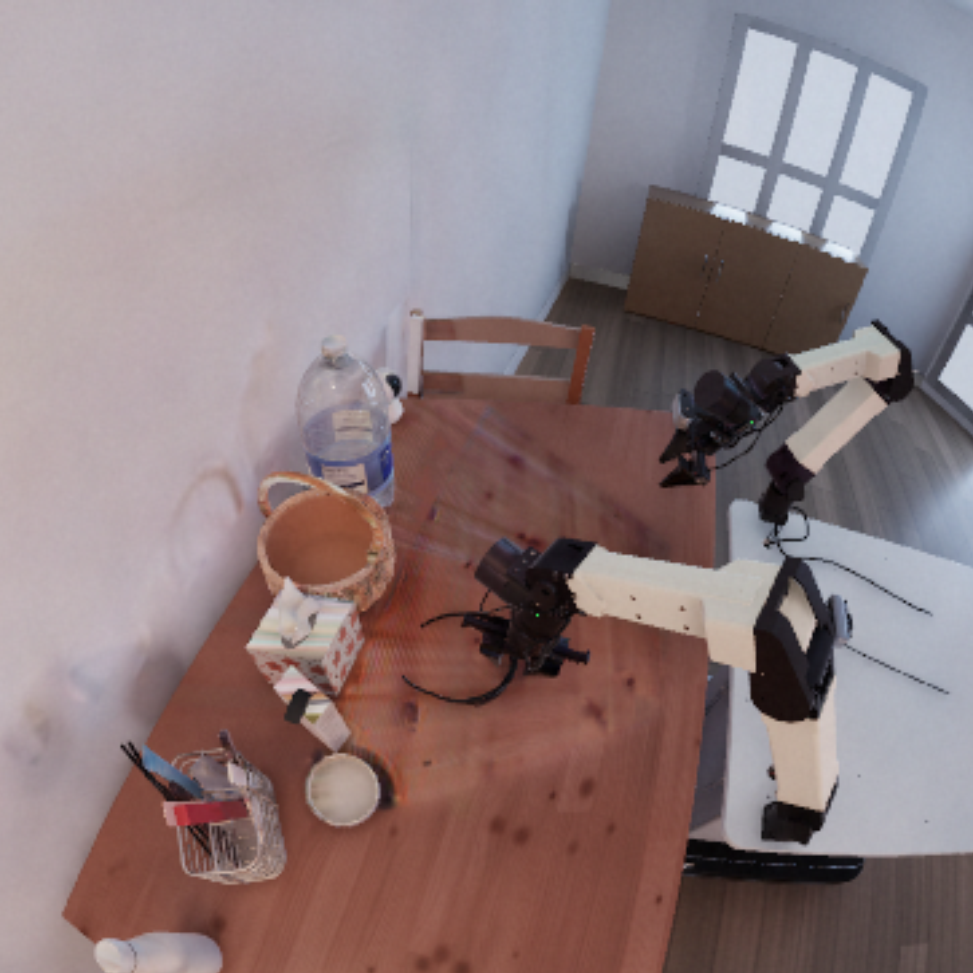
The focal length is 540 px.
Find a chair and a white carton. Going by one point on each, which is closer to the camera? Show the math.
Chair: at (529, 392), depth ≈ 125.7 cm
White carton: at (336, 733), depth ≈ 63.3 cm
Comparison: 63.3 < 125.7
Closer to the camera: white carton
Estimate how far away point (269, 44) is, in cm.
45.3
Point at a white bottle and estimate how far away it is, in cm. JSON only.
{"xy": [183, 950], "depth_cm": 36.4}
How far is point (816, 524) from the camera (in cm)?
102.9
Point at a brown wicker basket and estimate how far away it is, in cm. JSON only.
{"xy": [355, 529], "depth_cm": 88.8}
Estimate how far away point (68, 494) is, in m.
0.436
